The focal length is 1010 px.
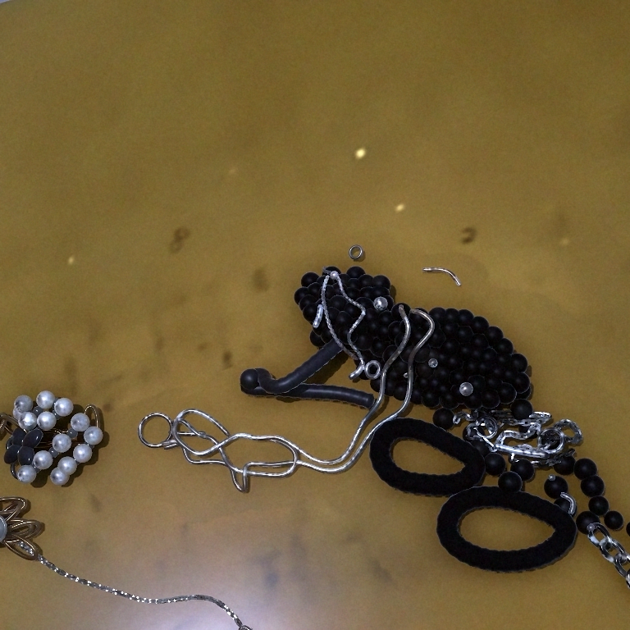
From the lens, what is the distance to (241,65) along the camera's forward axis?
1.192 feet

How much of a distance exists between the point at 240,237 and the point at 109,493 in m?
0.094

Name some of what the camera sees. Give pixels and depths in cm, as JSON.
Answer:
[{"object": "silver necklace", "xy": [43, 559], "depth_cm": 30.3}, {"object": "black hair tie", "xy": [489, 495], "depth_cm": 29.3}, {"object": "silver chain", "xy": [606, 545], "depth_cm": 28.6}, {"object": "silver jewelry", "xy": [235, 469], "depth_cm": 30.6}, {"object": "white pearl bracelet", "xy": [23, 417], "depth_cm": 31.0}]

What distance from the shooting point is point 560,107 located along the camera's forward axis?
0.346 m

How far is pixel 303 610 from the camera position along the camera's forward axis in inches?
11.51

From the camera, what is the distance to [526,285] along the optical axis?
0.323 m

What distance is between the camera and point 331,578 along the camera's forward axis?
29.5 cm

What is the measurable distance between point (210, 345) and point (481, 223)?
9.8cm

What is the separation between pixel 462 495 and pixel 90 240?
5.92 inches

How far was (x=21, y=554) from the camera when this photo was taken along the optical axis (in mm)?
303

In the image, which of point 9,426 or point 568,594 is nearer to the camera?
point 568,594

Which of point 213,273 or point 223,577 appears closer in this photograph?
point 223,577

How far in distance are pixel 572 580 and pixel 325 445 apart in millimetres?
82

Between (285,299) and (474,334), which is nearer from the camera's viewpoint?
(474,334)

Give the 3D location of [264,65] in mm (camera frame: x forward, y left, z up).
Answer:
(362, 18, 90)

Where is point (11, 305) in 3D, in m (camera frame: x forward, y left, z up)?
(0.336, 0.101, 0.003)

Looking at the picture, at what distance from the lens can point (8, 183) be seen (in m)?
0.354

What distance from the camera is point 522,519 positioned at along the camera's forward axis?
0.973 ft
